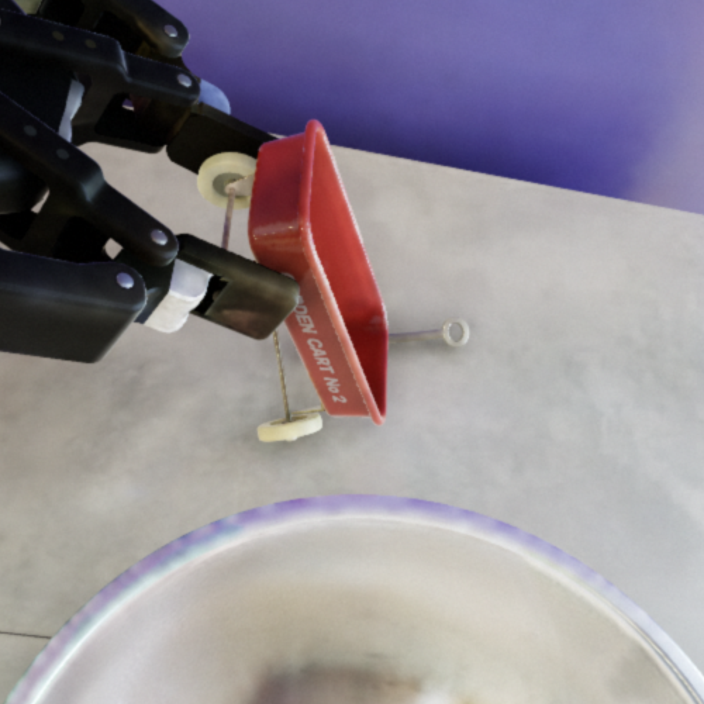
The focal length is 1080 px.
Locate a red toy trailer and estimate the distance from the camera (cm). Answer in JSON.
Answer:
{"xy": [338, 327], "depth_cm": 31.3}

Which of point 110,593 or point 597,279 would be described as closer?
point 110,593

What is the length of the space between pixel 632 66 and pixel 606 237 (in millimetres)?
71

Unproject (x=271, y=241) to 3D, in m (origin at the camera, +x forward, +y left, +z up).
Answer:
(0.292, 0.022, 0.030)

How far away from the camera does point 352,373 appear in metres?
0.34

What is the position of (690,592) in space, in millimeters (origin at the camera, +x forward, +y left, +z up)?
(374, -119, -84)

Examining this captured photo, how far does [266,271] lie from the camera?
295mm

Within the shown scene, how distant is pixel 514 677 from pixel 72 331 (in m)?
0.16

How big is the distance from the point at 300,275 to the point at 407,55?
0.597 ft

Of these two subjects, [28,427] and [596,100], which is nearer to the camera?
[28,427]

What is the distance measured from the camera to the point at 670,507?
15.42 inches

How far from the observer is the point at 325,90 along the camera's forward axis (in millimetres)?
465

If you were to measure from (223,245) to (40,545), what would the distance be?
0.11m

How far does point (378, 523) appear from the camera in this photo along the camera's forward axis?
0.29 meters

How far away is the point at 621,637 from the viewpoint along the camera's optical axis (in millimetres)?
284

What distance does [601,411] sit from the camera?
40.9cm

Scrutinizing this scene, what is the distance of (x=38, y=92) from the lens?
11.13 inches
